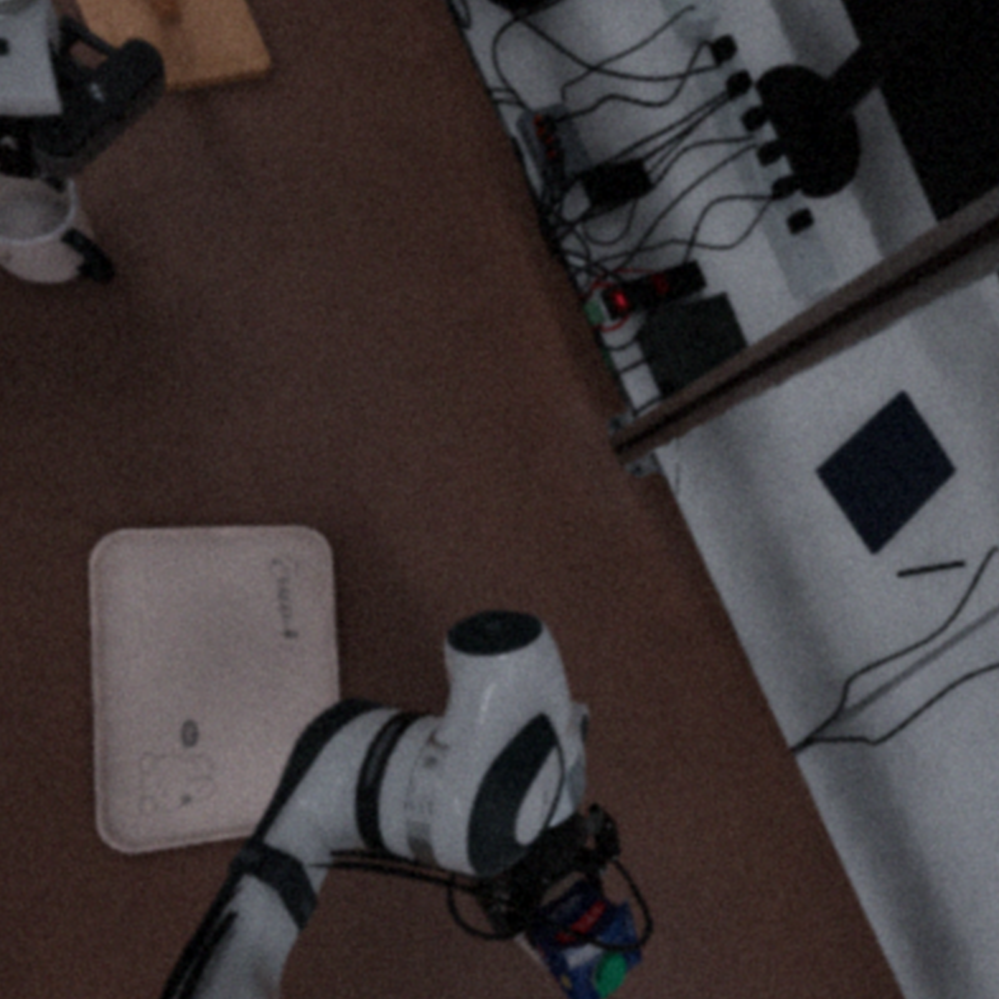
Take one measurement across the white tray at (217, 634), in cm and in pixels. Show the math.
True span ≈ 31.0 cm
Edges: (211, 526), (219, 838)
Apparent span = sqrt((219 - 211)^2 + (838 - 526)^2) = 312 px
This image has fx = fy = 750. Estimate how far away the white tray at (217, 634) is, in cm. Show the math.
Distance = focal length * true span / apparent span = 750 * 31.0 / 312 = 74.5 cm
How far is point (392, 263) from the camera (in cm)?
86.0
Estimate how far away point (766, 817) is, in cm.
96.7
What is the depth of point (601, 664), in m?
0.905
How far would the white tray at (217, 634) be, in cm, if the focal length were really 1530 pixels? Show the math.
Distance = focal length * true span / apparent span = 1530 * 31.0 / 312 = 152.0 cm
